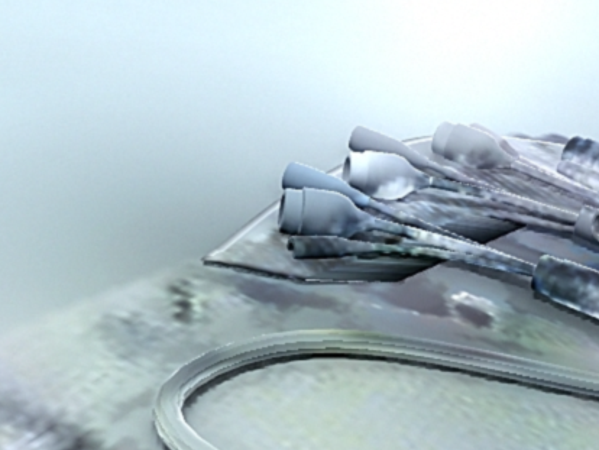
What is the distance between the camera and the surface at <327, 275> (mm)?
The surface at <327, 275> lies at roughly 302 millimetres from the camera.
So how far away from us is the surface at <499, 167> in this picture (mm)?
The surface at <499, 167> lies at roughly 404 millimetres from the camera.
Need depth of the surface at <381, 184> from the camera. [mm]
The picture puts the surface at <381, 184> at a depth of 355 millimetres.
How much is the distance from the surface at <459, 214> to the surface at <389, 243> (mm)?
The estimated distance from the surface at <389, 243> to the surface at <459, 214> is 46 millimetres.
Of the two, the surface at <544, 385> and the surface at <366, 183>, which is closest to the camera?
Between the surface at <544, 385> and the surface at <366, 183>, the one more in the foreground is the surface at <544, 385>.
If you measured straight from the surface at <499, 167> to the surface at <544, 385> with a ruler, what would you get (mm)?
The surface at <499, 167> and the surface at <544, 385> are 157 millimetres apart.
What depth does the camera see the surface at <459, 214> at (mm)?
From where the picture was taken, the surface at <459, 214> is about 362 millimetres away.
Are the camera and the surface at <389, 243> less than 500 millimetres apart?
yes
